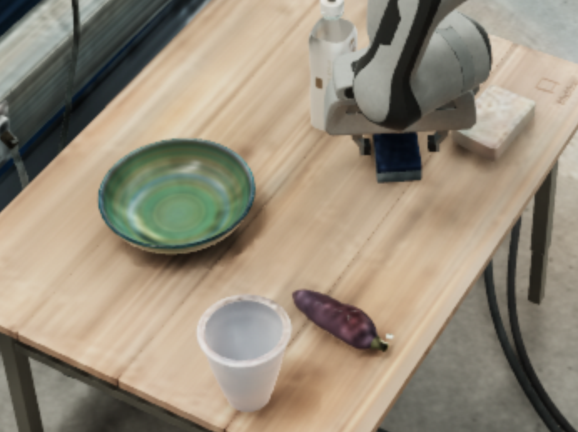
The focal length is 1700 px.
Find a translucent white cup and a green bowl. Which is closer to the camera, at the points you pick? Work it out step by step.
Translucent white cup: pixel (229, 324), depth ≈ 199.0 cm
Green bowl: pixel (174, 195), depth ≈ 225.7 cm
Comparison: 199.0 < 225.7
Closer to the camera: translucent white cup
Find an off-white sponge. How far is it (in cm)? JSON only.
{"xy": [501, 129], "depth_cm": 232.4}
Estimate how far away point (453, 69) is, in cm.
203.8
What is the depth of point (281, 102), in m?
2.410
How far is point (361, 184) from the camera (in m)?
2.282
